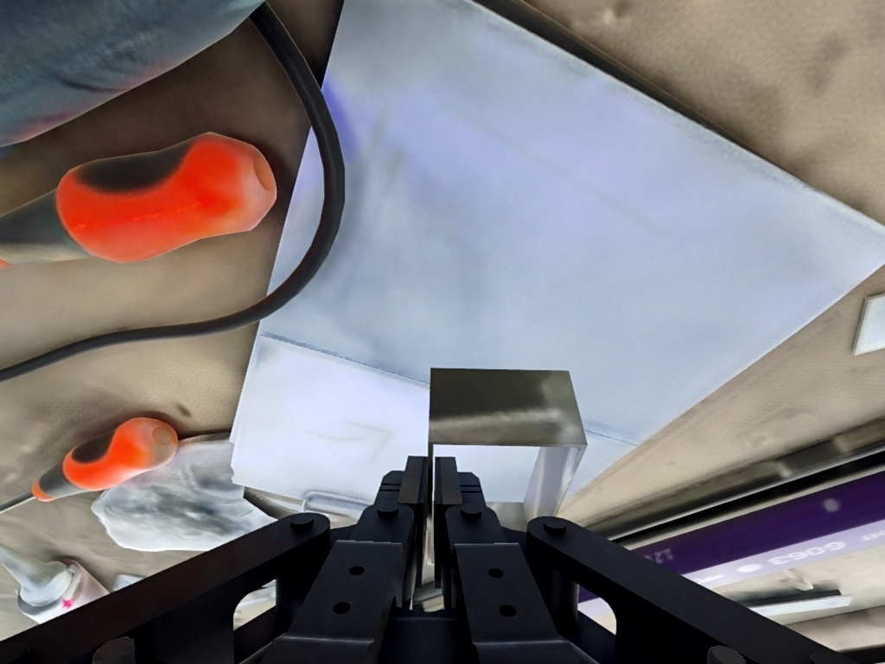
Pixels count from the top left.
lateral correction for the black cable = Left
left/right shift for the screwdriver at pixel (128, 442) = 16.6cm left
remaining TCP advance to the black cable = 0.9cm
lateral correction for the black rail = 20.8cm right
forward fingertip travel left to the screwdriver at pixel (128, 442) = 10.3cm
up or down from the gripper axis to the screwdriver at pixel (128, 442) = Down
